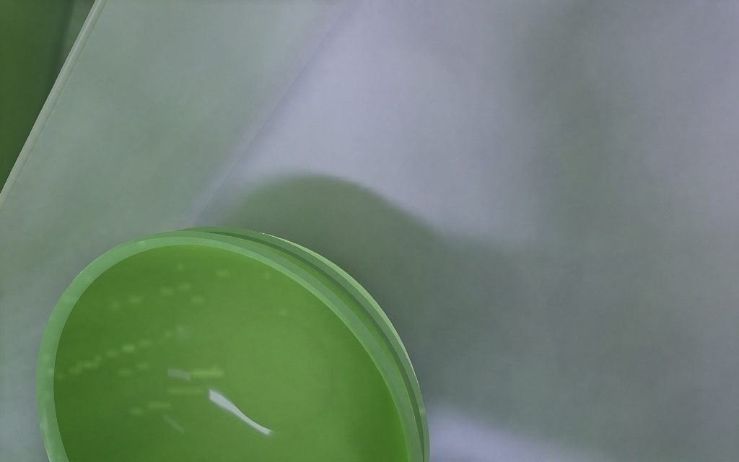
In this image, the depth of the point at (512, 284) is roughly 15 centimetres.
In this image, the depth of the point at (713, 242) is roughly 13 centimetres.
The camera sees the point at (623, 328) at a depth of 14 centimetres.
